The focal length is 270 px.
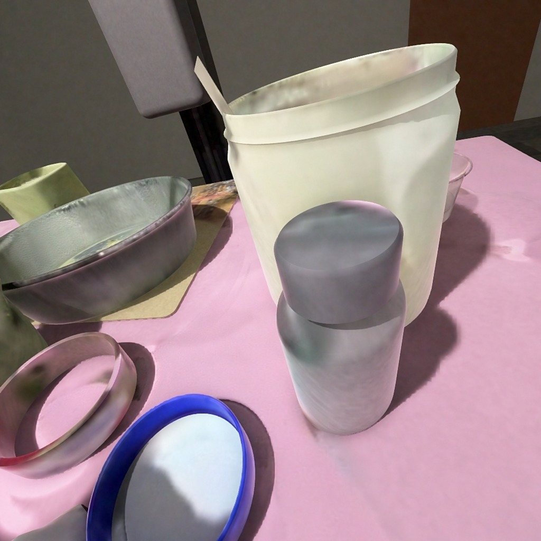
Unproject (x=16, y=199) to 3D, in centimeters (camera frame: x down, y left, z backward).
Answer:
(-9.4, 33.7, -36.4)

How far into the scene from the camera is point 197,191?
482 mm

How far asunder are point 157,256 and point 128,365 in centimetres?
10.3

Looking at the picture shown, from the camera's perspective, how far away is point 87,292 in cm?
22.7

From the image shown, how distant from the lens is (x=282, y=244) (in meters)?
0.091

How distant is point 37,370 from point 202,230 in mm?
212

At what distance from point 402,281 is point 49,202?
0.447 meters

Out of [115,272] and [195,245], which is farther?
[195,245]

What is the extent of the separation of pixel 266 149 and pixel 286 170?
0.013 m

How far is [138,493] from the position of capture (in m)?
0.129

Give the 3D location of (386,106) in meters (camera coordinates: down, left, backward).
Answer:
(-0.058, -0.041, -0.097)

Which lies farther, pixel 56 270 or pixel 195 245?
pixel 195 245

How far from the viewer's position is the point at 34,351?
0.211 m

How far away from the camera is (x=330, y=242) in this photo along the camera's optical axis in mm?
86

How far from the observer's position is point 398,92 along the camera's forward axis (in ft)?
0.312

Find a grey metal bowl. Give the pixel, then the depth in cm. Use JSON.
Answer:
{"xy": [67, 263], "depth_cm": 35.6}

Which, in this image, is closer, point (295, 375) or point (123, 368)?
point (295, 375)

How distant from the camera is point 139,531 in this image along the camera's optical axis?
11.8 centimetres
